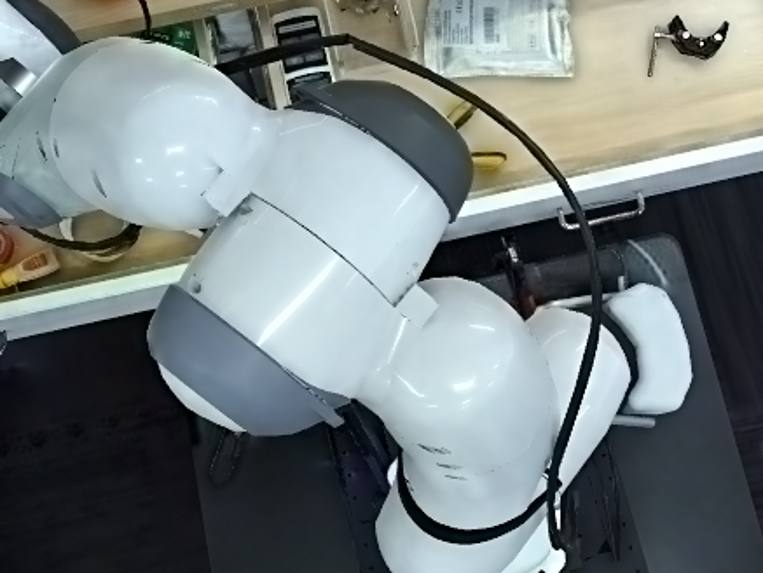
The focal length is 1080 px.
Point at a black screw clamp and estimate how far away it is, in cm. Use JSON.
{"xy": [709, 44], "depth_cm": 136.5}
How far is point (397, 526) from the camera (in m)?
0.81
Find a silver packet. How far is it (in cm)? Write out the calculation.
Position in the image: (463, 13)
Edge pixels: (426, 20), (568, 20)
Size in pixels = 568 − 426 = 142 px
Real size ≈ 18.4 cm
Distance = focal length × real size ÷ size in pixels = 1080 × 18.4 ÷ 142 = 139.9 cm
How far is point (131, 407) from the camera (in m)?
1.99
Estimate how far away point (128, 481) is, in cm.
195.4
